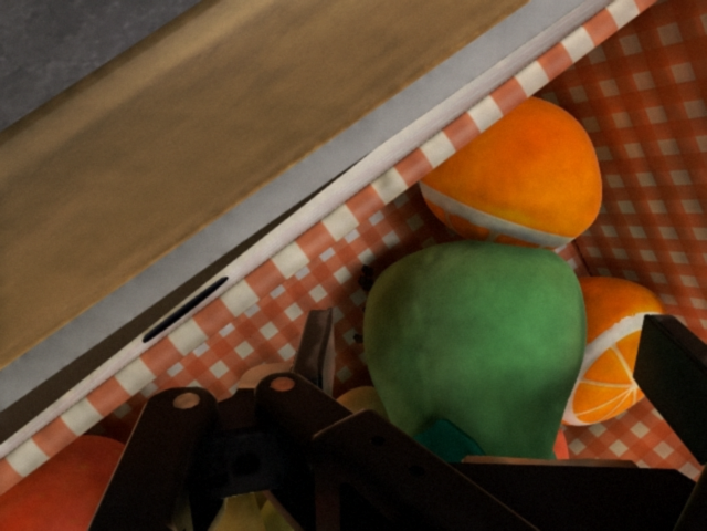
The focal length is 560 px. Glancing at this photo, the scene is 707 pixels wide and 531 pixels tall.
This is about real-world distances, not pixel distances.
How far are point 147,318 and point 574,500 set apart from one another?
0.145m

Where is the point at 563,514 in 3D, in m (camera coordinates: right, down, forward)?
(0.032, 0.038, 0.085)

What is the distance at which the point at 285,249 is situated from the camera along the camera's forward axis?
0.094 metres

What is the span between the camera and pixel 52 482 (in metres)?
0.142

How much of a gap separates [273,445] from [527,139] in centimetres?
9.9

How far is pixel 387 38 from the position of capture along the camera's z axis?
6.1cm

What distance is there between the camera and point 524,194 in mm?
145

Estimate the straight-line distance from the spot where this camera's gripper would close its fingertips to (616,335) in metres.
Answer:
0.050

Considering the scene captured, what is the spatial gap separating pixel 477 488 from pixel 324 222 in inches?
1.88

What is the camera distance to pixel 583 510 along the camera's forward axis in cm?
8.6

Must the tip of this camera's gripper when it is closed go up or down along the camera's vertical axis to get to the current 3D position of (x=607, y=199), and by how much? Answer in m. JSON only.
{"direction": "up", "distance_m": 0.039}

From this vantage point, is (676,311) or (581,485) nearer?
(581,485)

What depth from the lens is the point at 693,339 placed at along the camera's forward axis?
0.451ft

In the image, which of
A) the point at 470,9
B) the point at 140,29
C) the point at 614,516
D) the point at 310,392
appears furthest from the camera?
the point at 140,29

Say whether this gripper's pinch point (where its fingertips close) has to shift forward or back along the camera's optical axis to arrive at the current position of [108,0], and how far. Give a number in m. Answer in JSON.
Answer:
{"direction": "forward", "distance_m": 0.595}

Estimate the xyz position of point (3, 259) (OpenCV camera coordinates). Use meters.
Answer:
(-0.035, -0.001, 0.056)

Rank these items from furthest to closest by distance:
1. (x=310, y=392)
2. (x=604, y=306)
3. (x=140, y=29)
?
(x=140, y=29) > (x=604, y=306) > (x=310, y=392)

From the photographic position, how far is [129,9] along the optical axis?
2.550ft

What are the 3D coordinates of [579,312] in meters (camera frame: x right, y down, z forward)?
(0.061, 0.013, 0.151)

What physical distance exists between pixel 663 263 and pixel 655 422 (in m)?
0.064

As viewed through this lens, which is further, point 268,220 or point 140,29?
point 140,29

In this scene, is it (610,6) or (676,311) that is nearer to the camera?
(610,6)

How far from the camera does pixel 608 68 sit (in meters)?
0.153

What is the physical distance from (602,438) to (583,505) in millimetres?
144

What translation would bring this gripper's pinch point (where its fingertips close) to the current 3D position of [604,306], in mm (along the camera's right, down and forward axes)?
(45, -4, 13)

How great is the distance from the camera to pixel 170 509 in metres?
0.083

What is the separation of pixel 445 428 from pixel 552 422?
0.094ft
